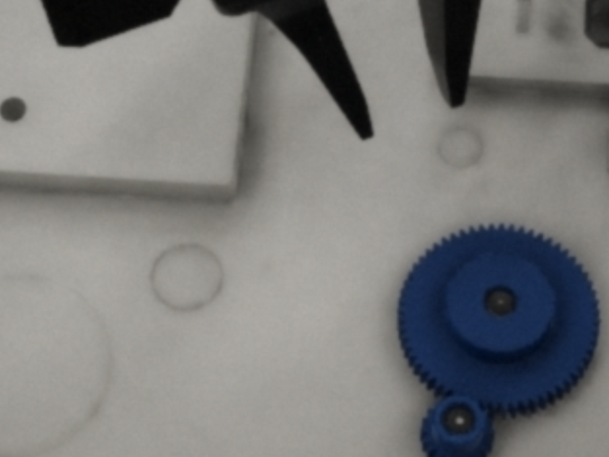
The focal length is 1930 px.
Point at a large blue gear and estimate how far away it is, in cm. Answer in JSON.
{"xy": [541, 290], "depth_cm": 59.3}
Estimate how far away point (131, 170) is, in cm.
62.7
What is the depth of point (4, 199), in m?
0.641
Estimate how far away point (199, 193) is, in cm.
63.0
